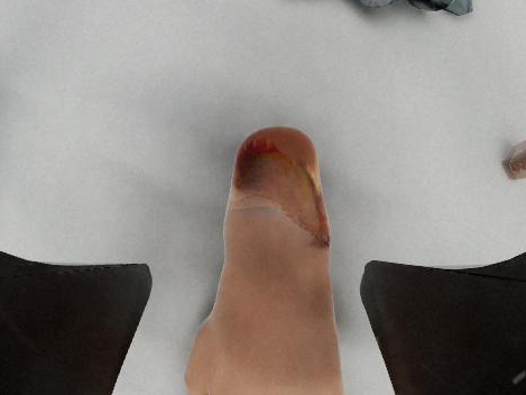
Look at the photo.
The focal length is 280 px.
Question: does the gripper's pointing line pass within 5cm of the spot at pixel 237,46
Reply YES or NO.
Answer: NO

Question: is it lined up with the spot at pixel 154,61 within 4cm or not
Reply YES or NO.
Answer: NO

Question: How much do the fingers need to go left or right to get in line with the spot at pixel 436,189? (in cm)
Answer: right by 11.5cm

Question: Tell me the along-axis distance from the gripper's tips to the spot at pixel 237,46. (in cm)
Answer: 11.4cm

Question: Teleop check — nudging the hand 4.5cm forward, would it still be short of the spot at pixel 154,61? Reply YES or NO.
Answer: YES

